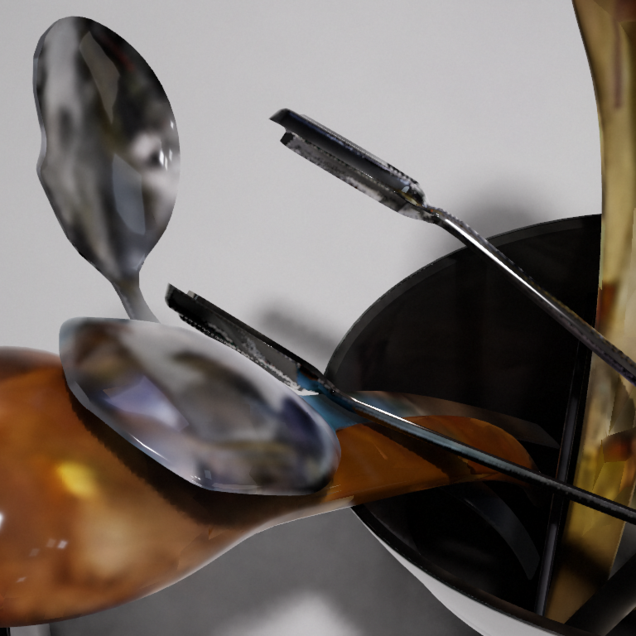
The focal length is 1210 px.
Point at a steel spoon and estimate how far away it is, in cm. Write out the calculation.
Location: (94, 201)
Edges: (102, 24), (114, 288)
Size in pixels = √((114 − 102)² + (288 − 24)²) = 264 px
True size ≈ 6.1 cm
Depth = focal length × true size ÷ size in pixels = 1210 × 6.1 ÷ 264 = 28.0 cm
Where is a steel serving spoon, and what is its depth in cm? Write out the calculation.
Location: (266, 428)
Edges: (58, 338), (333, 476)
Size in pixels = √((333 − 58)² + (476 − 338)²) = 308 px
True size ≈ 6.7 cm
Depth = focal length × true size ÷ size in pixels = 1210 × 6.7 ÷ 308 = 26.3 cm
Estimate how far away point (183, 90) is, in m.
0.533
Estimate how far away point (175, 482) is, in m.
0.254
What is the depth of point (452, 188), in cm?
50.7
